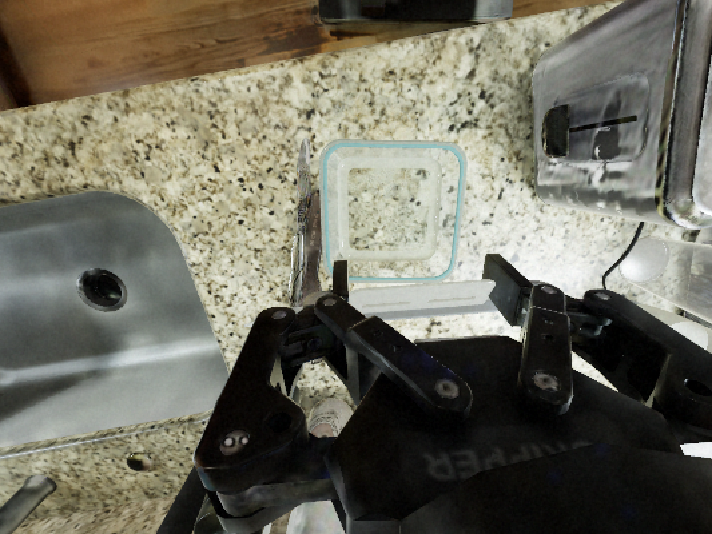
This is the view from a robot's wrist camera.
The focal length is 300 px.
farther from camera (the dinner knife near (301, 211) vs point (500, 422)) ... The dinner knife near (301, 211).
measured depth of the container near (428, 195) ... 0.39 m.
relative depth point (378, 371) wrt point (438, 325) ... -0.35 m.
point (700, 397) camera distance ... 0.07 m.
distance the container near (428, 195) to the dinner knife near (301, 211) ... 0.17 m.
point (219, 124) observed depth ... 0.37 m.
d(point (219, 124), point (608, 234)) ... 0.54 m.
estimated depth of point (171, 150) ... 0.38 m.
